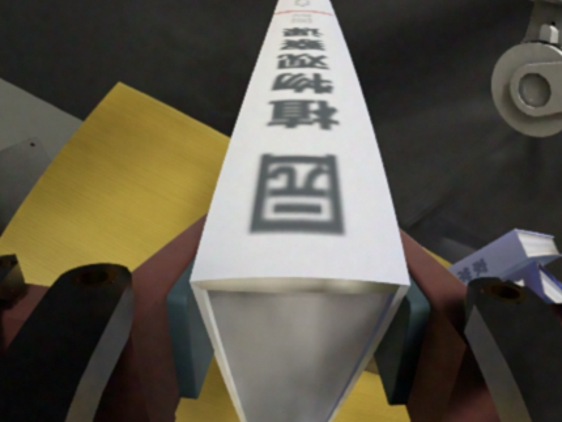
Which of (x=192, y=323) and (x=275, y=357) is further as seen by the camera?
(x=275, y=357)

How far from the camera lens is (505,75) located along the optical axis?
0.684 ft

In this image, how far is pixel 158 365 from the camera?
0.146 feet

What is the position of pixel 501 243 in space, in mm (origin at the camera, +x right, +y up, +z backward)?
(233, -33, -340)

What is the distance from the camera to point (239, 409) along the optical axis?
99 millimetres

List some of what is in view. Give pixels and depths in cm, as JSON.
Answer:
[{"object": "white book", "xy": [322, 314], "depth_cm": 5.9}]

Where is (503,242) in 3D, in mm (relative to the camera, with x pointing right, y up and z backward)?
(235, -31, -337)

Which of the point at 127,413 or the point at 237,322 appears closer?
the point at 127,413

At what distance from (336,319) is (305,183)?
0.024m

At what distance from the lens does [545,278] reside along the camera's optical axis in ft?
0.917

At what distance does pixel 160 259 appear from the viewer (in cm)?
6.0

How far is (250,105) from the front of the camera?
0.089m

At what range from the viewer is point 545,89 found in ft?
0.622

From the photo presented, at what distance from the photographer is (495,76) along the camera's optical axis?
21.4cm

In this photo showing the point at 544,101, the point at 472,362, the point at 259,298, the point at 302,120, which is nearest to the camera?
the point at 472,362

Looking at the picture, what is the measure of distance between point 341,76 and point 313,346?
0.076 meters

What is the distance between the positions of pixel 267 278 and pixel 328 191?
0.067 feet
